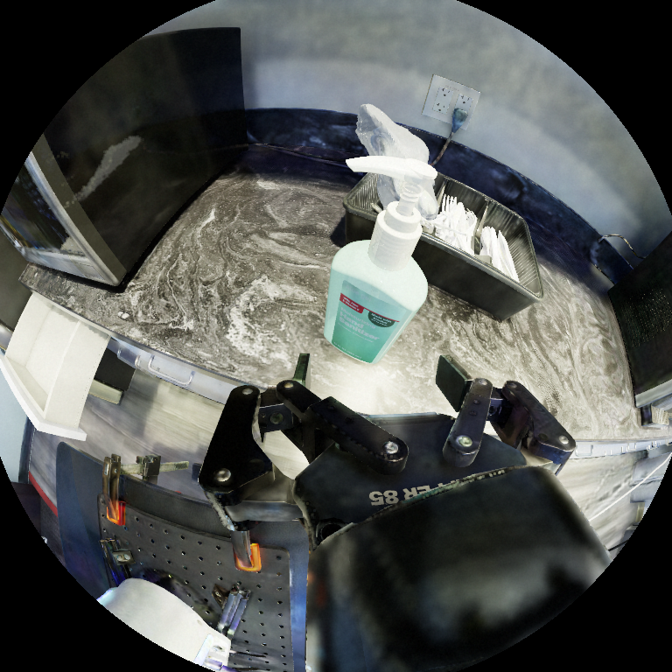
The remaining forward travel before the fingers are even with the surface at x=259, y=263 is 18.2 centimetres.
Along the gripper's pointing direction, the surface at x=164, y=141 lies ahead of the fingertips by 17.0 centimetres.
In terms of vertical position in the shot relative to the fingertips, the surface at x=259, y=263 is further up.
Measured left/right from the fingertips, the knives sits 27.8 centimetres to the right.
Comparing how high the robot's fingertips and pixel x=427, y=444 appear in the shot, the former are higher.
